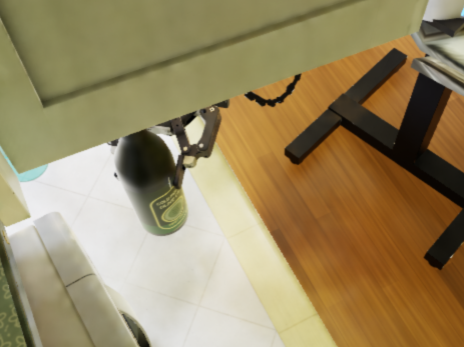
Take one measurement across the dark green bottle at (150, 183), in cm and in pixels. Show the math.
Physical span ≈ 6.1 cm
Opposite edges: (125, 193), (175, 175)
Span in pixels = √((175 − 125)² + (193 − 175)²) = 53 px
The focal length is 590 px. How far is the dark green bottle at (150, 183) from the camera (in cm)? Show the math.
Distance = focal length × physical span ÷ span in pixels = 590 × 6.1 ÷ 53 = 67.9 cm
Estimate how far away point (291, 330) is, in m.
0.77
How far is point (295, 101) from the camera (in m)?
2.09
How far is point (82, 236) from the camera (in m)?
0.84
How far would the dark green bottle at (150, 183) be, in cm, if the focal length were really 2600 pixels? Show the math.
Distance = focal length × physical span ÷ span in pixels = 2600 × 6.1 ÷ 53 = 299.2 cm
